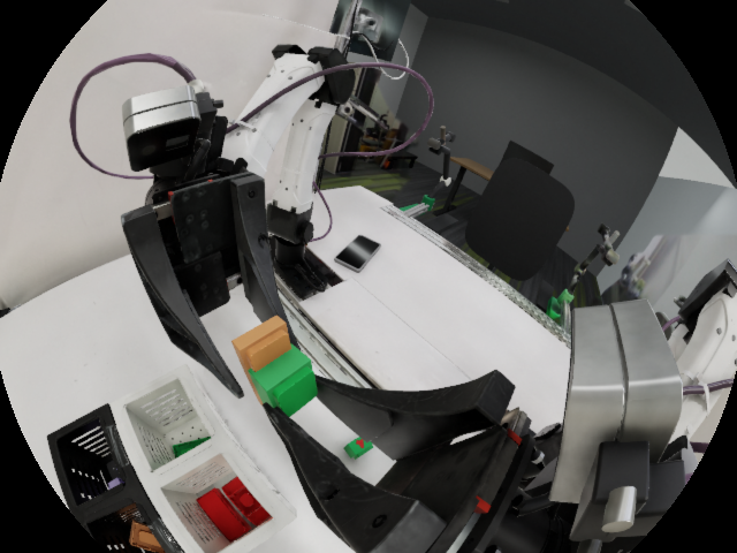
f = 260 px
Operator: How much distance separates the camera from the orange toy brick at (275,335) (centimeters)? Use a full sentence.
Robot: The distance between the camera and the orange toy brick at (275,335) comes out to 13.4 centimetres.
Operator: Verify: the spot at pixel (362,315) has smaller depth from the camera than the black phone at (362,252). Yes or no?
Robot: yes
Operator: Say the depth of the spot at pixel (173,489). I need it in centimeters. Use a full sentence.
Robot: The spot at pixel (173,489) is at a depth of 13.9 centimetres.
